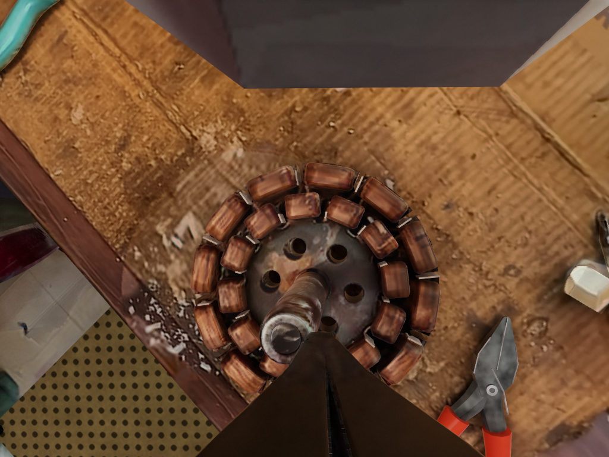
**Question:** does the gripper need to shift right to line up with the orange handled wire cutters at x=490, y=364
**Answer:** yes

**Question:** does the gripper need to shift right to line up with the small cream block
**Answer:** yes

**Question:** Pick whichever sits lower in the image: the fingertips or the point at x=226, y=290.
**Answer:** the fingertips

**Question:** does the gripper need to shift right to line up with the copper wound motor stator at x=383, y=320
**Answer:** yes

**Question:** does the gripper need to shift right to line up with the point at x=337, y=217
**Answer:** yes

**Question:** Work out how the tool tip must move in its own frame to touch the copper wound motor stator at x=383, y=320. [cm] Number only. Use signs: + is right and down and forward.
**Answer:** 3.4, 3.5, 7.1

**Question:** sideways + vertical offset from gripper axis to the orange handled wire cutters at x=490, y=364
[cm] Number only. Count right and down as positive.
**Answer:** 10.3, 8.0

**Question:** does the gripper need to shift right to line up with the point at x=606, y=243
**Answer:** yes

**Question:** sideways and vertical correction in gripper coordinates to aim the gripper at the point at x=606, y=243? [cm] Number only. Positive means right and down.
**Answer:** 17.0, 1.3

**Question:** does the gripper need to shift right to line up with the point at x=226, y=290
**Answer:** no

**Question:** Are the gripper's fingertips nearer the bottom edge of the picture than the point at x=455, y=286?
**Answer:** yes

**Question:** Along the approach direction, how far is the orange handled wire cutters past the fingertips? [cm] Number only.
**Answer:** 9.4

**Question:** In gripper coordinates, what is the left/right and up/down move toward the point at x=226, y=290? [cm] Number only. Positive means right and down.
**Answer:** -4.4, 2.5

